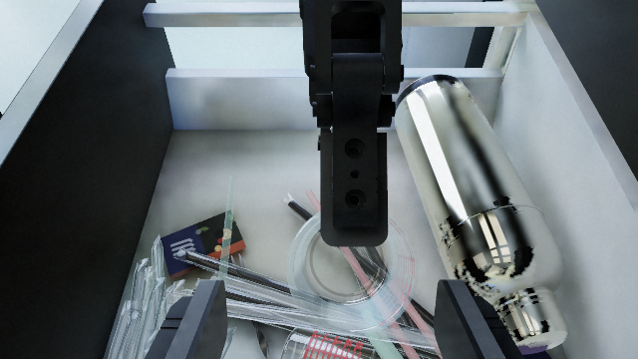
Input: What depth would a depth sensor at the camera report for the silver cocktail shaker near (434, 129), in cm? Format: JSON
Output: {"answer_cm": 34.7}
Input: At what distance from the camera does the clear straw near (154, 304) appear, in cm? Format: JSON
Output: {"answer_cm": 30.4}
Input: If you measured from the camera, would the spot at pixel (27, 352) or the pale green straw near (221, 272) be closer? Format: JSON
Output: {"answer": "spot at pixel (27, 352)"}
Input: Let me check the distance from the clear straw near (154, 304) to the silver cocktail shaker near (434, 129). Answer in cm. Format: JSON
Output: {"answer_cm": 23.6}
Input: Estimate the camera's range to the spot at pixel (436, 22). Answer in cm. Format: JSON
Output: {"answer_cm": 37.4}
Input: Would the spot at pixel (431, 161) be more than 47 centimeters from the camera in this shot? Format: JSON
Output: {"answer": false}
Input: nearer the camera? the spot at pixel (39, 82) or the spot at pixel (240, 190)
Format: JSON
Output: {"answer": "spot at pixel (39, 82)"}
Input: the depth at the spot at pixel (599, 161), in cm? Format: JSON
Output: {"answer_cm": 26.5}
